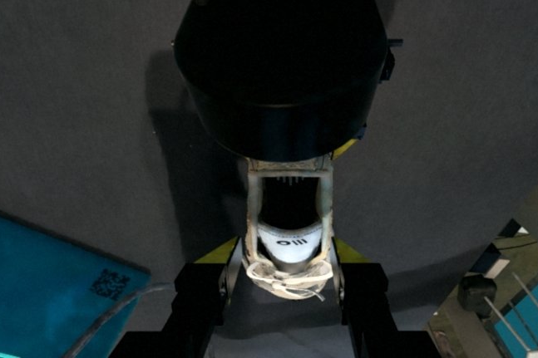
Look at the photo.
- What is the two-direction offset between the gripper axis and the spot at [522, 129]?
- Move the gripper 257 mm right and 55 mm up.
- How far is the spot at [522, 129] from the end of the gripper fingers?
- It measures 298 mm.
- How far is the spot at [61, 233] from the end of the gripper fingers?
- It measures 392 mm.
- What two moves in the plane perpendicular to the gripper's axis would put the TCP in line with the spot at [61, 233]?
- The in-plane displacement from the gripper axis to the spot at [61, 233] amounts to 334 mm left and 99 mm down.
